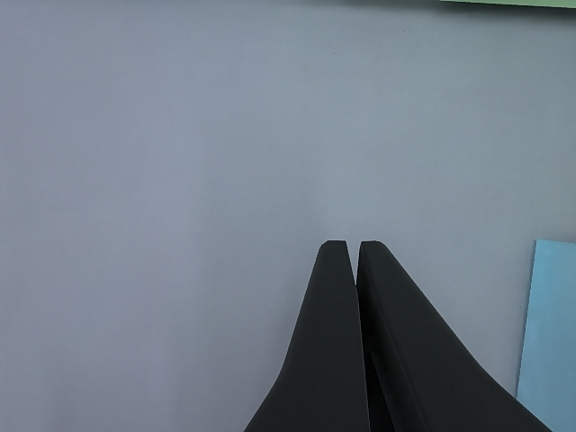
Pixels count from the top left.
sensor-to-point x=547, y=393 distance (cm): 15.9
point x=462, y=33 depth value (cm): 16.3
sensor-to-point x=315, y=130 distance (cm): 16.3
